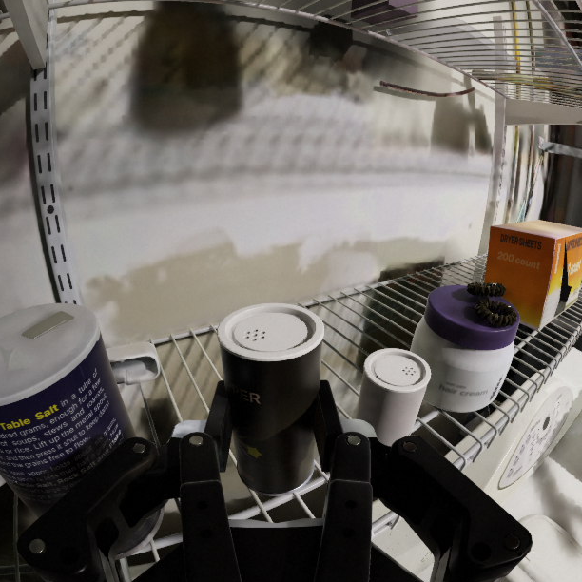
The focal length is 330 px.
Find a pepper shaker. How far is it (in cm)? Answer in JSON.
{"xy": [267, 366], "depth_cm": 11.2}
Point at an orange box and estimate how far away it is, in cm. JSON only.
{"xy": [540, 284], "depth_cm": 32.3}
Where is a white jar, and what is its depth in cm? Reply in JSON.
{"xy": [468, 382], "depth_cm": 23.4}
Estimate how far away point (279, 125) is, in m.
0.37
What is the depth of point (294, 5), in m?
0.31
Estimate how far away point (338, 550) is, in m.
0.06
